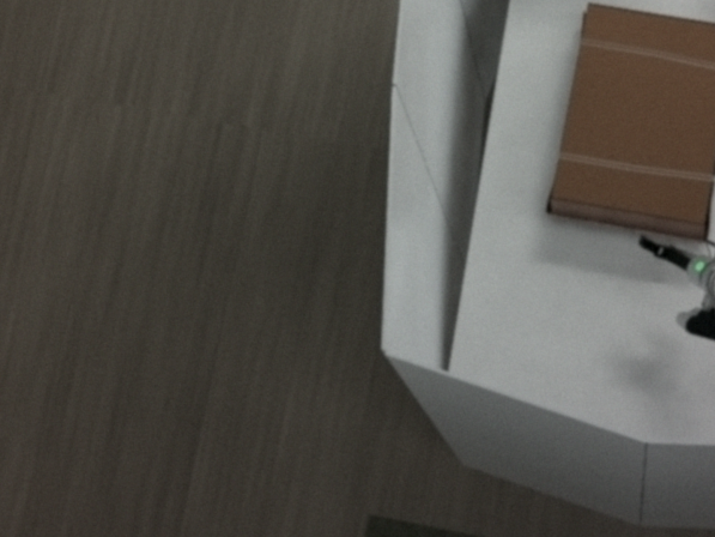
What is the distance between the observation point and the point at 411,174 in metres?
3.919

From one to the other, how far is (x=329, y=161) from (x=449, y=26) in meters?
1.046

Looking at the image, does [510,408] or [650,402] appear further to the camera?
[650,402]

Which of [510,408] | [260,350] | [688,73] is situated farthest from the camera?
[260,350]

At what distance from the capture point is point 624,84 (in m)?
4.488

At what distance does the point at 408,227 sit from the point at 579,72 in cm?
74.5

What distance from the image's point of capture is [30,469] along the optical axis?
5.392 metres

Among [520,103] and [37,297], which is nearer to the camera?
[520,103]

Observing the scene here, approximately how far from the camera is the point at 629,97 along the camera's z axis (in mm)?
4483

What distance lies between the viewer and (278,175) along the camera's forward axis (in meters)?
5.446

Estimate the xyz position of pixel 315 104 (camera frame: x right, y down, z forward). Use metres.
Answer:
(-0.094, -0.367, 5.464)

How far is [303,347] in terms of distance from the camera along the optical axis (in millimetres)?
5373

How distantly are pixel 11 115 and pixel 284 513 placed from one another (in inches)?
43.62

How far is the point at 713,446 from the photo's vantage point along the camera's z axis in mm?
3515

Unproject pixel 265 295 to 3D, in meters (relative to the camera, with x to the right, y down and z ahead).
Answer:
(-0.205, 0.060, 5.402)

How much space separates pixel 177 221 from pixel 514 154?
3.541 feet

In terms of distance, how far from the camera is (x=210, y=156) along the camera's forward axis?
17.947 feet
